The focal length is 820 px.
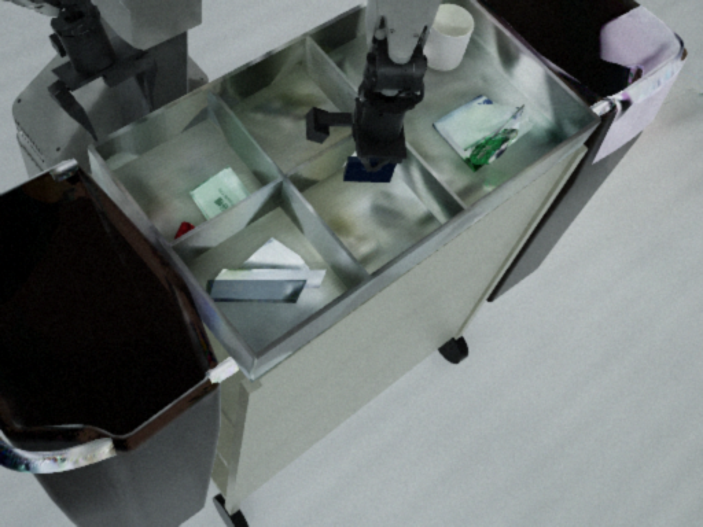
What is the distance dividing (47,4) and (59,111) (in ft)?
3.573

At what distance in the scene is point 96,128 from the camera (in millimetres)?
2040

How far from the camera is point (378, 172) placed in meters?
1.240

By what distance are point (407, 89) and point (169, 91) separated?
951mm

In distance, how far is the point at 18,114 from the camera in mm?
2055

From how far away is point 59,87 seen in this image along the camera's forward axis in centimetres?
108.6

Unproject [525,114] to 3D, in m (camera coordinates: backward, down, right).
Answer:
(-1.477, -0.268, 0.312)

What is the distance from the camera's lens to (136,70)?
42.88 inches

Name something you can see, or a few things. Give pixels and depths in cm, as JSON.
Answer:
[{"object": "small dark box", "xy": [350, 172], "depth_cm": 123.6}, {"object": "tissue pack", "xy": [456, 125], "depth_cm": 145.9}, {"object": "long dark slim box", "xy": [225, 291], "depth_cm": 124.3}, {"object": "white packet", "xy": [268, 260], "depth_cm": 130.4}, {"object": "green packet", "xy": [501, 143], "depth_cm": 139.6}]

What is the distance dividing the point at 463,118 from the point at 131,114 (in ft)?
2.799

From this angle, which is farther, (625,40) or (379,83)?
(625,40)

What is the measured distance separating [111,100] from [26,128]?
22.5 cm

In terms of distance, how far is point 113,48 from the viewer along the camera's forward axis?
1074mm

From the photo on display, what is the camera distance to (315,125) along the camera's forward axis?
1.122 m

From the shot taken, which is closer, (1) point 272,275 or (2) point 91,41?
(2) point 91,41

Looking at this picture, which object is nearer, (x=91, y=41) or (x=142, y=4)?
(x=91, y=41)

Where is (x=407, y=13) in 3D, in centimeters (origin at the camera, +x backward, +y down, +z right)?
(-102.3, -31.2, 6.9)

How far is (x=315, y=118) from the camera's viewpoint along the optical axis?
3.702 feet
